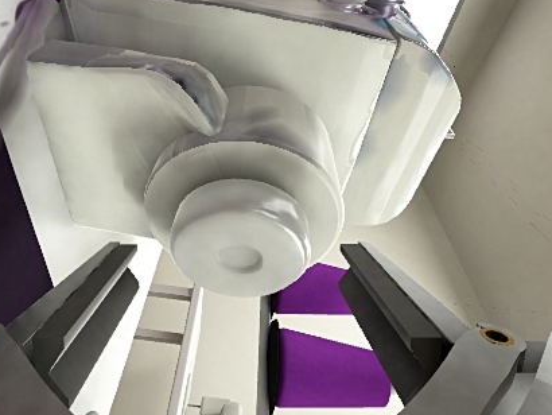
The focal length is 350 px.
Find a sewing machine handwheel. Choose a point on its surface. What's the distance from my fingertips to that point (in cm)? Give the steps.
Where the fingertips would meet: at (238, 253), depth ≈ 16.2 cm
Sewing machine handwheel: at (271, 251), depth ≈ 15.5 cm
Ahead = object depth - fingertip depth = 15.5 - 16.2 = -0.7 cm
Right of the fingertips ≈ 1.4 cm
Down from the fingertips ≈ -0.2 cm
Total distance = √(ahead² + right² + down²) = √((-0.7)² + 1.4² + (-0.2)²) = 1.6 cm
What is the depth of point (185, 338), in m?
1.451
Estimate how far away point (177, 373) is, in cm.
134.5
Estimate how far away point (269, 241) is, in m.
0.151
